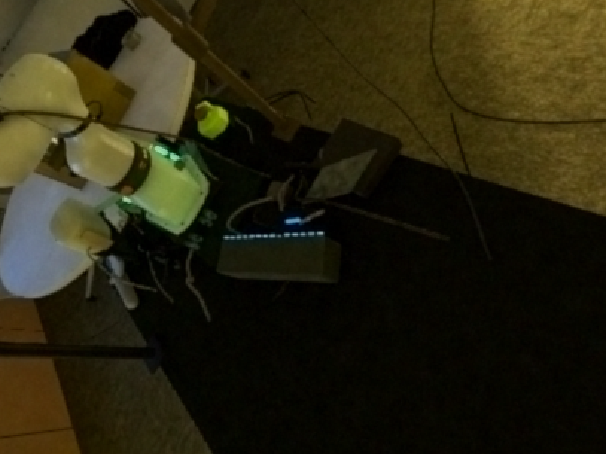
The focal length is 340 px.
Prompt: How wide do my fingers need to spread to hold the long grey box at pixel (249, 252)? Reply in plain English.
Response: About 7.3cm.

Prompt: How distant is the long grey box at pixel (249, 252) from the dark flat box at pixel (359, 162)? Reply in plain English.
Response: Roughly 25.7cm in a straight line.

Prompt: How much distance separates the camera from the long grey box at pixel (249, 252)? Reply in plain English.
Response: About 63.3cm.

